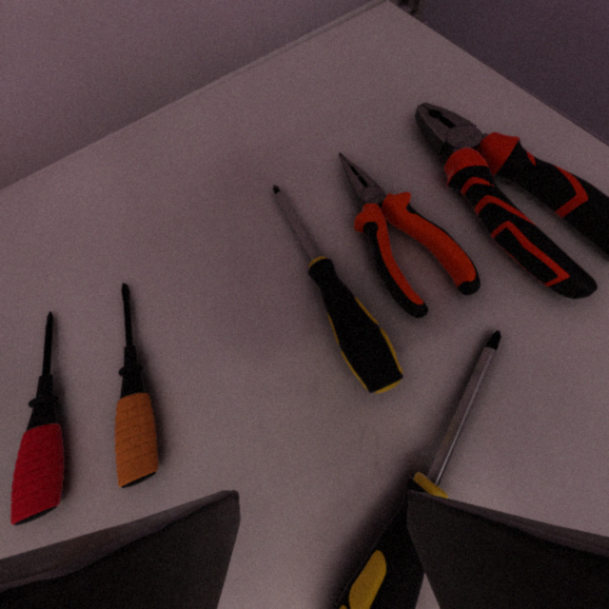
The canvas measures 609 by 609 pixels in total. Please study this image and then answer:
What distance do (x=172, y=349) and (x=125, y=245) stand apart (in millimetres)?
133

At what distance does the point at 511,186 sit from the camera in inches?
7.12

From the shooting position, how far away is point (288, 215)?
0.645 feet

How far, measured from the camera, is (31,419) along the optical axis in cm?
16.6

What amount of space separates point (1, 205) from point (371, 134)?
471 millimetres

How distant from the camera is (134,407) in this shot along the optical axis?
0.154 metres

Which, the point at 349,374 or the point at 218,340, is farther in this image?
the point at 218,340

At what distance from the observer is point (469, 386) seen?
0.440 feet

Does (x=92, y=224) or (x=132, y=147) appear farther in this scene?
(x=132, y=147)

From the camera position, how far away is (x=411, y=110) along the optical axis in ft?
0.738

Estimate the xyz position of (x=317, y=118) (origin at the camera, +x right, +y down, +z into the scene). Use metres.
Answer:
(0.014, -0.205, 0.244)

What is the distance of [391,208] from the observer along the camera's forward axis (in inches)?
6.78

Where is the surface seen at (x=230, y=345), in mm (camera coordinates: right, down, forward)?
(-59, 33, 176)

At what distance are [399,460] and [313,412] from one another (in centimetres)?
5.8

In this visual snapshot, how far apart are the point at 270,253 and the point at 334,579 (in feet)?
0.714

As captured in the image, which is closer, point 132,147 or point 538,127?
point 538,127

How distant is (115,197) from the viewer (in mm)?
257

